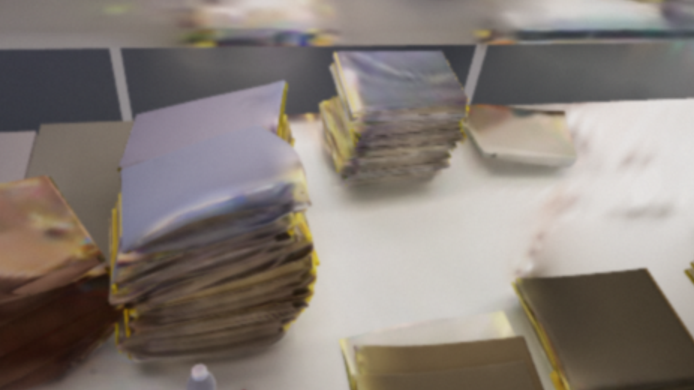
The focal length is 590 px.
For the surface at [619, 381] versus the surface at [281, 92], the deeper object is the surface at [281, 92].
For the surface at [412, 153] versus the surface at [610, 387], the deeper object is the surface at [412, 153].
For the surface at [463, 371] versus the surface at [532, 149], the deeper object is the surface at [532, 149].
The segment joining the surface at [619, 381] and the surface at [463, 371] has a length of 0.39 m.
The surface at [36, 260] appears at a camera distance of 1.22 m.
The actual distance between the surface at [281, 92] and the surface at [532, 149] is close to 0.97 m.
